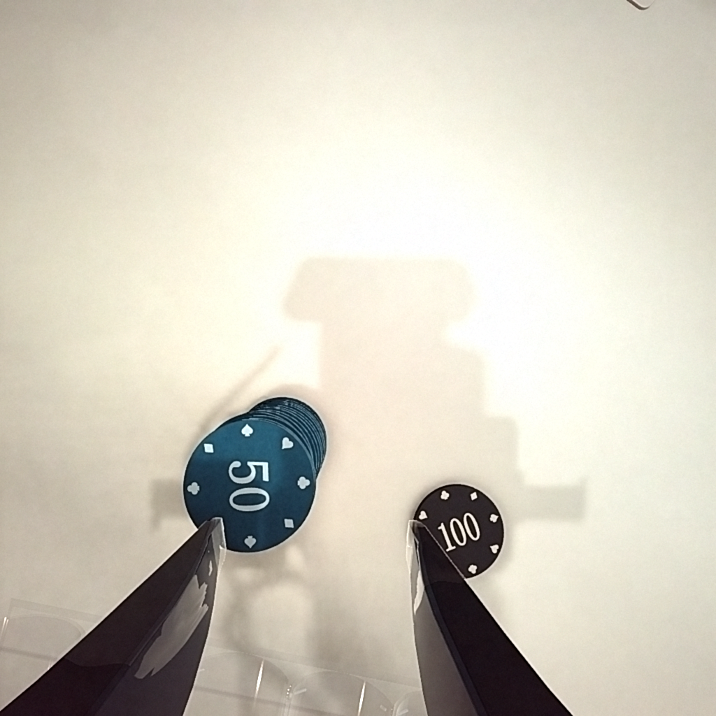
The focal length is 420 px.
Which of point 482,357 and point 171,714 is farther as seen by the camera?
point 482,357

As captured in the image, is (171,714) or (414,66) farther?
(414,66)

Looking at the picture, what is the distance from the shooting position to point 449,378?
184mm

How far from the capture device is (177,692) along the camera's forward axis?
7.7cm

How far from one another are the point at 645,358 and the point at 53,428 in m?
0.261

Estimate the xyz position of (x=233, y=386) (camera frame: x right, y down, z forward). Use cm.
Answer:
(-5.4, 1.2, 18.2)

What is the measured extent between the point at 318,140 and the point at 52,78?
0.412 feet

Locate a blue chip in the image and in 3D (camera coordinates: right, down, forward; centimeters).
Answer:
(255, 503), at (-3.0, 4.3, 12.3)

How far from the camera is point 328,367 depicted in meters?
0.183

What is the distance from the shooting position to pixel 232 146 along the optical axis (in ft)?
0.625

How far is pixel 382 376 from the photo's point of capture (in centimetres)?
18.4

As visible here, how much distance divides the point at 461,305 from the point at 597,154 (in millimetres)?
96

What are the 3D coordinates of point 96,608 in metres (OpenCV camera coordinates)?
(-0.109, 0.104, 0.174)

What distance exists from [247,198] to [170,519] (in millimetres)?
145

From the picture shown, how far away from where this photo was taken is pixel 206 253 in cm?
18.6

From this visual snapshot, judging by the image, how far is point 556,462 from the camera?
0.182 metres

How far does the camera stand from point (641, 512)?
0.594 feet
